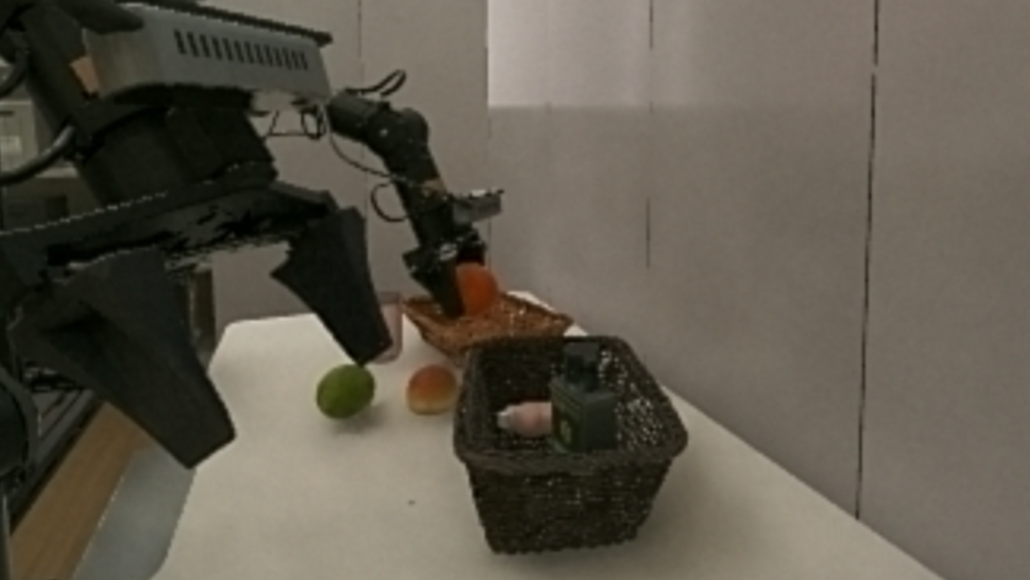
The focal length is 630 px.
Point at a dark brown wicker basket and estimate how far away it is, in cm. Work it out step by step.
Pixel: (540, 511)
Endpoints: (453, 450), (683, 428)
Size in pixels = sqrt((683 - 453)^2 + (450 - 428)^2) = 231 px
True size: about 19.3 cm
Depth = focal length * true size / size in pixels = 630 * 19.3 / 231 = 52.6 cm
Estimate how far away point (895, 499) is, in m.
0.527
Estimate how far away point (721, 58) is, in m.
0.726
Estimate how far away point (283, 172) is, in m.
1.772
